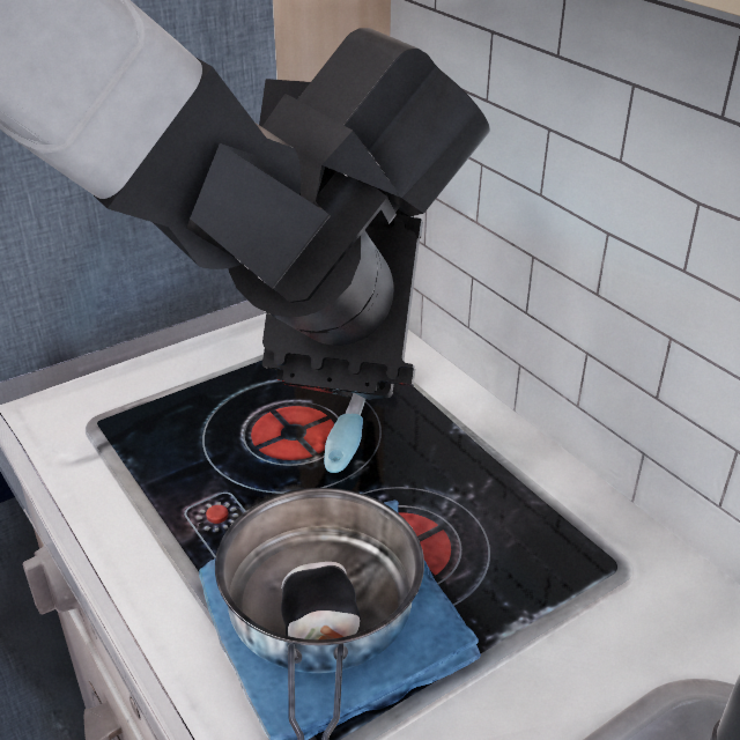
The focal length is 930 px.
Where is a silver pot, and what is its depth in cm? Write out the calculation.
Location: (315, 537)
Edges: (220, 539), (383, 650)
Size in pixels = √((383 − 220)² + (650 − 539)²) = 197 px
Actual size ≈ 9.3 cm
Depth = focal length × actual size / size in pixels = 930 × 9.3 / 197 = 43.9 cm
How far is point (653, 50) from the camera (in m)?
0.411
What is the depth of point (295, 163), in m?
0.337
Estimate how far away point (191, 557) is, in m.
0.484
